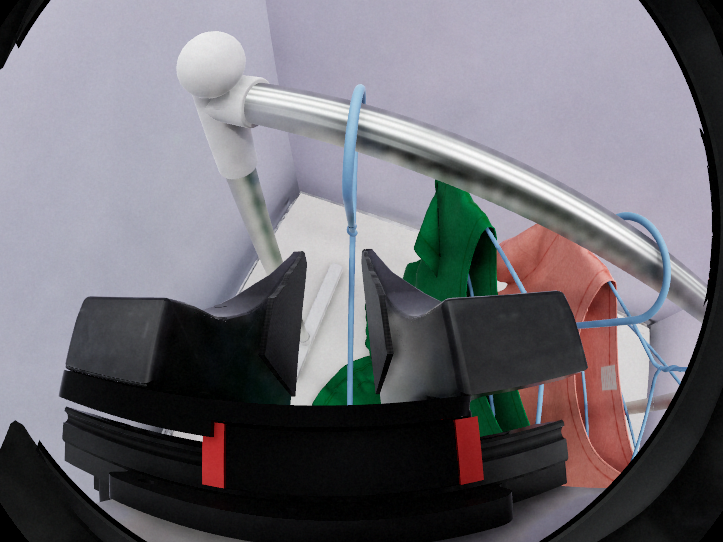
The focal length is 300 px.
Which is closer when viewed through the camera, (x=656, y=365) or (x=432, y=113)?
(x=656, y=365)

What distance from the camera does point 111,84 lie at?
20.2 cm

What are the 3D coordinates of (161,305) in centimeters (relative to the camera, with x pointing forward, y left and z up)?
(3.5, 2.8, -0.5)

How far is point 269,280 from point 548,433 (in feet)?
0.31

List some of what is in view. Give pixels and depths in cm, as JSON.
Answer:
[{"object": "blue hanger", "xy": [638, 217], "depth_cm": 9.0}]

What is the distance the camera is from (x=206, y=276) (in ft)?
1.77

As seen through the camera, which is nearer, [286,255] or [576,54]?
[576,54]

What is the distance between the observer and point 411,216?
716 millimetres

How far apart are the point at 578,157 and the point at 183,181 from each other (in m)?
0.64

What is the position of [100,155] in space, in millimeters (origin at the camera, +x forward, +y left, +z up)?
(233, 301, 130)

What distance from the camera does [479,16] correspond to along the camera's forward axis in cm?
27.2

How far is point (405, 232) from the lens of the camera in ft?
2.33

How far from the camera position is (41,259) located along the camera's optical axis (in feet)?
0.64

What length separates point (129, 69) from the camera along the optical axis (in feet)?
0.70

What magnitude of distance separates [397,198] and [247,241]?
14.12 inches

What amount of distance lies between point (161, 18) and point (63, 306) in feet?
1.21

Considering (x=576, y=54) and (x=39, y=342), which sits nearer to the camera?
(x=39, y=342)

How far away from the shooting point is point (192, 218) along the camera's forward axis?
1.453 ft
